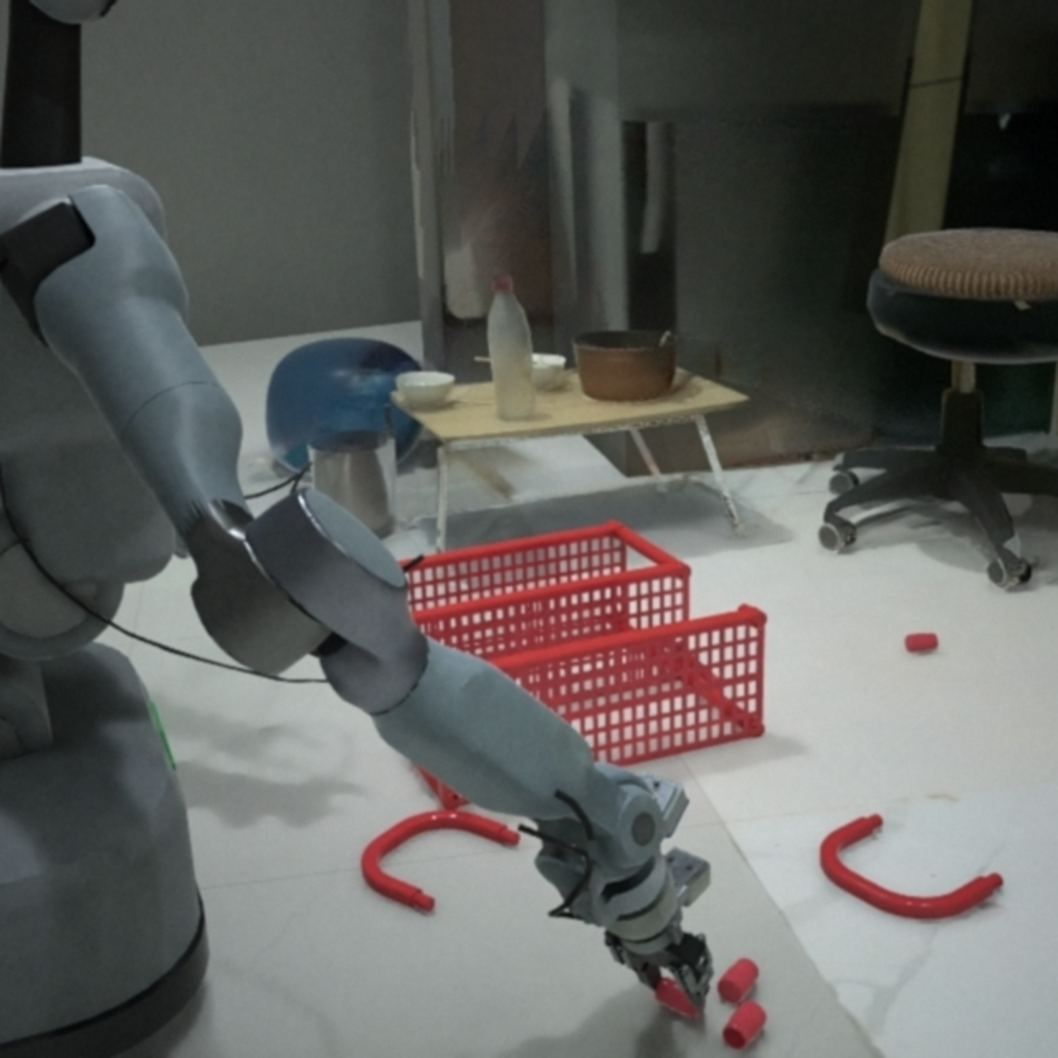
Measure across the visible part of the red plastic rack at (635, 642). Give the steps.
Physical size ≈ 51.2 cm
Edge pixels: (460, 550), (761, 737)
Apparent size = sqrt((761 - 460)^2 + (737 - 550)^2) = 354 px
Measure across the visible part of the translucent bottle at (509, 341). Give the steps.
Physical size ≈ 25.5 cm
Edge pixels: (502, 274), (518, 419)
Apparent size = sqrt((518 - 502)^2 + (419 - 274)^2) = 146 px
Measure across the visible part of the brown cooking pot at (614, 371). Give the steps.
Physical size ≈ 17.6 cm
Edge pixels: (576, 366), (675, 366)
Apparent size = 675 - 576 = 99 px
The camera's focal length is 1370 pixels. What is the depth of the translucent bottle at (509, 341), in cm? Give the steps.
Depth = focal length * physical size / apparent size = 1370 * 25.5 / 146 = 239.3 cm
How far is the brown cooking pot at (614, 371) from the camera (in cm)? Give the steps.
Depth = focal length * physical size / apparent size = 1370 * 17.6 / 99 = 243.6 cm
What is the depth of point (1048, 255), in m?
2.189
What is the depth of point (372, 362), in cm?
299.9
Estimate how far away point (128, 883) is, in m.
1.201
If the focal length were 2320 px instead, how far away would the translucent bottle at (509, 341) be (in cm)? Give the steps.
Depth = focal length * physical size / apparent size = 2320 * 25.5 / 146 = 405.2 cm
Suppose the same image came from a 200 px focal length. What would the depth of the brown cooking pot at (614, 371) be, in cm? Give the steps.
Depth = focal length * physical size / apparent size = 200 * 17.6 / 99 = 35.6 cm
